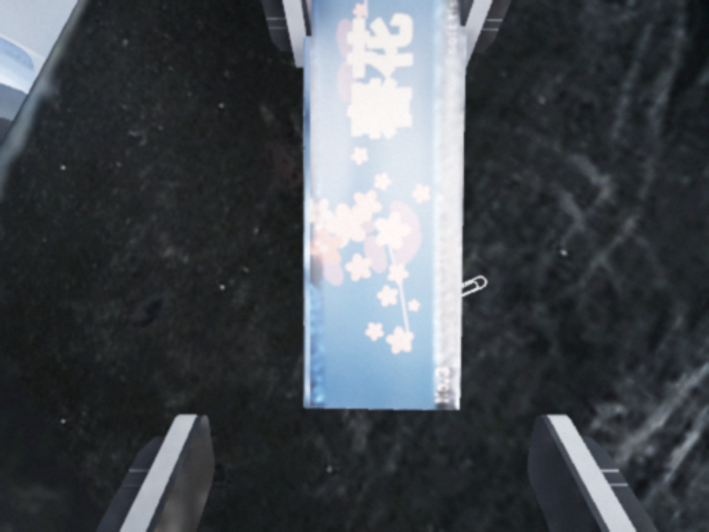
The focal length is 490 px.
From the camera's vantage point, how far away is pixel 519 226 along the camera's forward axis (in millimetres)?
296

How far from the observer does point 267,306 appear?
30.1 cm

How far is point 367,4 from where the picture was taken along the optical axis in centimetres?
14.6

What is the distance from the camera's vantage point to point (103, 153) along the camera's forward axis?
11.49 inches

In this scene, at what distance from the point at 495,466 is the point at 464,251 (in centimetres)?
13.9

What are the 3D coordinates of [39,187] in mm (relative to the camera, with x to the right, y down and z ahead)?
(-190, -47, 294)

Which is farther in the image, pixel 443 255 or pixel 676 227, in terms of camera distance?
pixel 676 227

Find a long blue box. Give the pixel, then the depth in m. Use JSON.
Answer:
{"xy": [363, 90], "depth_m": 0.148}

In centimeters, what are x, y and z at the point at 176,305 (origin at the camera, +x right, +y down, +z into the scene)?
(-11.0, 2.4, 30.1)

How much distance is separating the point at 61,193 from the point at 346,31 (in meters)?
0.23

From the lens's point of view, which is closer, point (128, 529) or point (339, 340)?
point (128, 529)

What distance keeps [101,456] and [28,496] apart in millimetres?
56

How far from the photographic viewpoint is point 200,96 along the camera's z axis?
288 millimetres

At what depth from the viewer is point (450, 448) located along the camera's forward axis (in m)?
0.31

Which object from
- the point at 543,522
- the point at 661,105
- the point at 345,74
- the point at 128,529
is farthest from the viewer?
the point at 543,522

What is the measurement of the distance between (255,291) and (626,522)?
23.7cm

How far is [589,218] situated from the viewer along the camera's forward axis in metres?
0.29

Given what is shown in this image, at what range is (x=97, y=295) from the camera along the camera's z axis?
300mm
